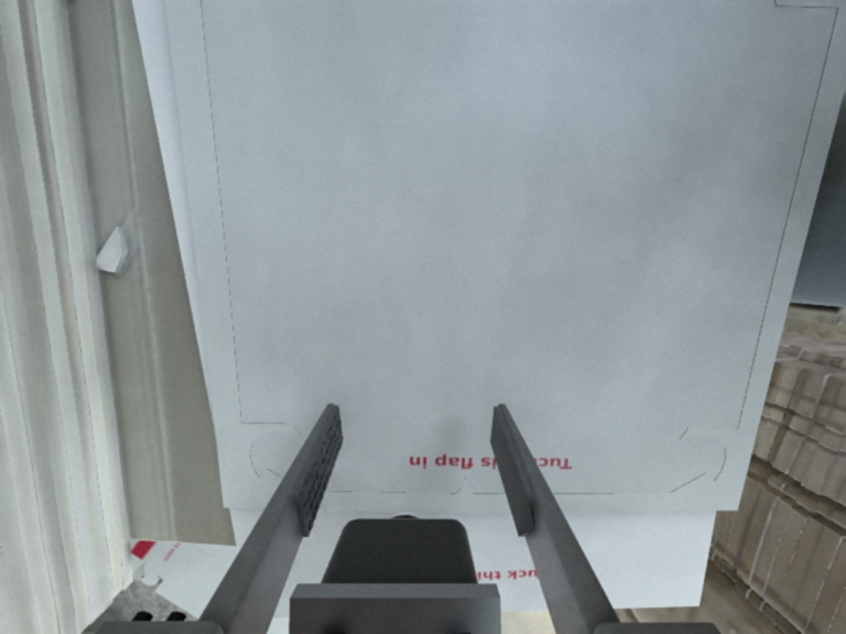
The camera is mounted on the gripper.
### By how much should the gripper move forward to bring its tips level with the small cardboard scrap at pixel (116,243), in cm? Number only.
7.8

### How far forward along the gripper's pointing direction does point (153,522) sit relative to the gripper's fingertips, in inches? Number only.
1.6

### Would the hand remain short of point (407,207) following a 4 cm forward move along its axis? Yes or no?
yes

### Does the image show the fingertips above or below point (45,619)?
above

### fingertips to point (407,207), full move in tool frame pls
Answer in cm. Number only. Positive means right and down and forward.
-0.6, -11.2, 6.3

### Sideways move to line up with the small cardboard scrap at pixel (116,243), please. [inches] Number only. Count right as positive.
-8.4

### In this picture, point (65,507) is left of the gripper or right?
left

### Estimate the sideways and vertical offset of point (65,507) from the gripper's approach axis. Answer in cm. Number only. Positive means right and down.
-25.1, 8.9

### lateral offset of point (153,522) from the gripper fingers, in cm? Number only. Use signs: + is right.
-23.2

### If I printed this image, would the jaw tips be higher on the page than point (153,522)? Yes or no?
yes

